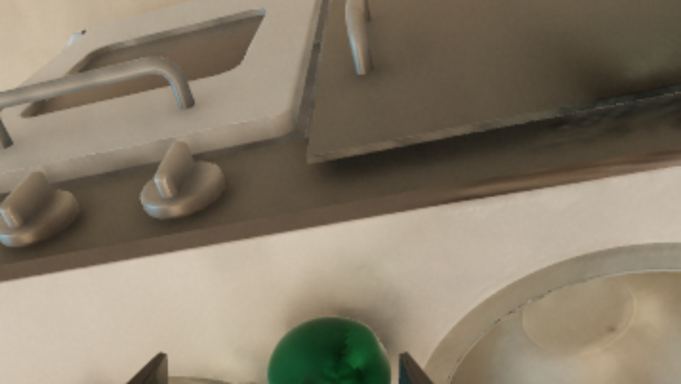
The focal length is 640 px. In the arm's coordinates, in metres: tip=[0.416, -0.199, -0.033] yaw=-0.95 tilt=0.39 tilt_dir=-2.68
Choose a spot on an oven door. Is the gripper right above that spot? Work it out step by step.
Oven door: pixel (117, 100)
Spot straight below the gripper: (293, 300)
Error right in the image ≈ -0.123 m
Error up in the image ≈ 0.005 m
Image right, in the arm's axes = (cos(yaw), sin(yaw)) = (cos(-0.95), sin(-0.95)) = (0.582, -0.813)
Image up, in the arm's axes = (-sin(yaw), cos(yaw)) = (0.813, 0.582)
Move = error right · image right + error up · image up = -0.123 · (0.582, -0.813) + 0.005 · (0.813, 0.582) = (-0.068, 0.103) m
Target = tip + move = (0.416, -0.199) + (-0.068, 0.103) = (0.348, -0.096) m
Length of the move = √((-0.068)² + 0.103²) = 0.123 m
Lined up (within 0.02 m)? 0.123 ≥ 0.02, so no
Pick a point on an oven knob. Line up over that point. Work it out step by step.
Oven knob: pixel (35, 203)
Spot straight below the gripper: (293, 300)
Error right in the image ≈ -0.120 m
Error up in the image ≈ 0.004 m
Image right, in the arm's axes = (cos(yaw), sin(yaw)) = (cos(-0.95), sin(-0.95)) = (0.582, -0.813)
Image up, in the arm's axes = (-sin(yaw), cos(yaw)) = (0.813, 0.582)
Move = error right · image right + error up · image up = -0.120 · (0.582, -0.813) + 0.004 · (0.813, 0.582) = (-0.067, 0.100) m
Target = tip + move = (0.416, -0.199) + (-0.067, 0.100) = (0.349, -0.099) m
Length of the move = √((-0.067)² + 0.100²) = 0.120 m
Lined up before the move (within 0.02 m)? 0.120 ≥ 0.02, so no
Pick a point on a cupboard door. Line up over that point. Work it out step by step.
Cupboard door: pixel (575, 16)
Spot straight below the gripper: (293, 300)
Error right in the image ≈ 0.128 m
Error up in the image ≈ 0.068 m
Image right, in the arm's axes = (cos(yaw), sin(yaw)) = (cos(-0.95), sin(-0.95)) = (0.582, -0.813)
Image up, in the arm's axes = (-sin(yaw), cos(yaw)) = (0.813, 0.582)
Move = error right · image right + error up · image up = 0.128 · (0.582, -0.813) + 0.068 · (0.813, 0.582) = (0.130, -0.064) m
Target = tip + move = (0.416, -0.199) + (0.130, -0.064) = (0.546, -0.263) m
Length of the move = √(0.130² + (-0.064)²) = 0.145 m
Lined up before the move (within 0.02 m)? 0.145 ≥ 0.02, so no
